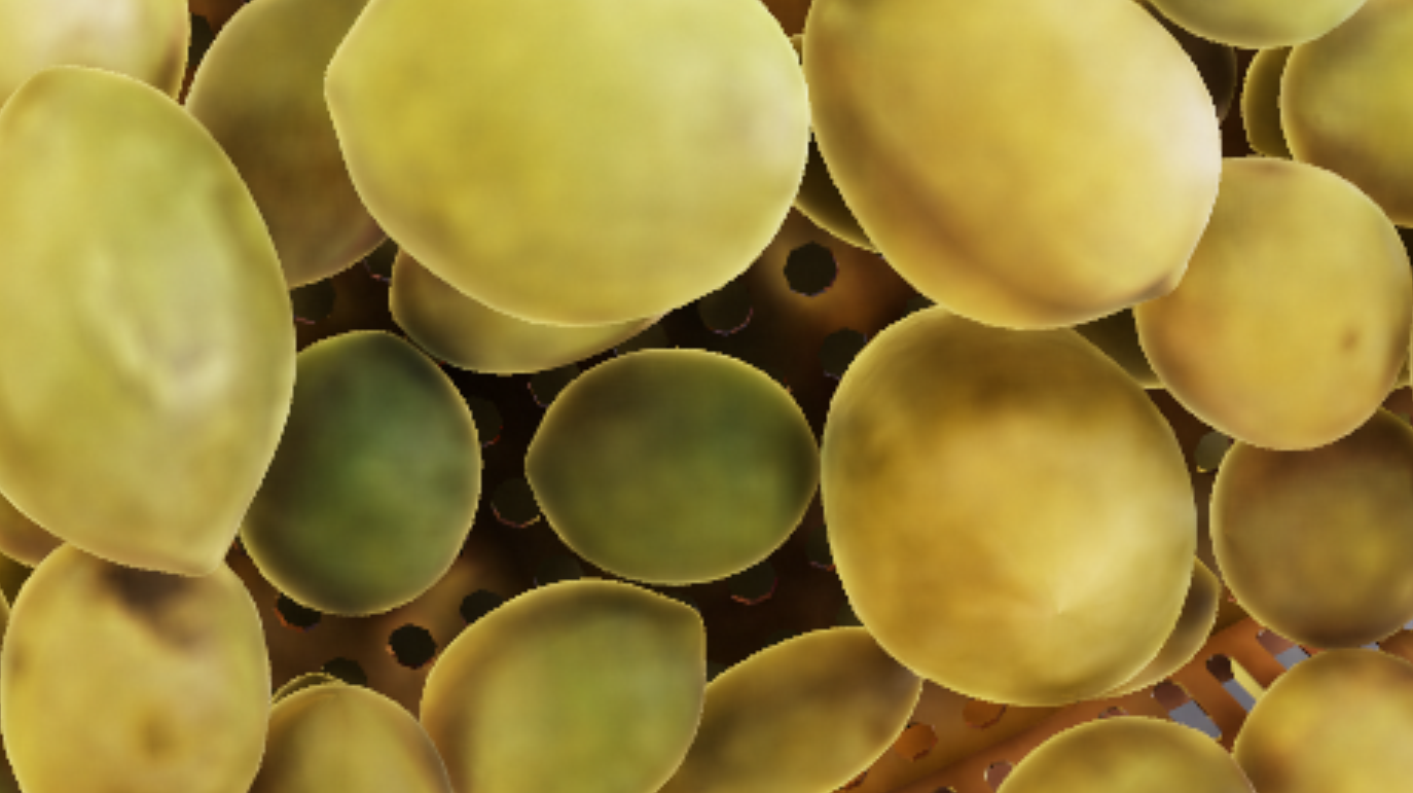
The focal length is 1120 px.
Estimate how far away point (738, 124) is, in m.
0.116
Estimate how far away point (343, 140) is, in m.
0.122
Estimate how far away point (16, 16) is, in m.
0.129
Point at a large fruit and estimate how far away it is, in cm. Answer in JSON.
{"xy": [1084, 529], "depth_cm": 16.9}
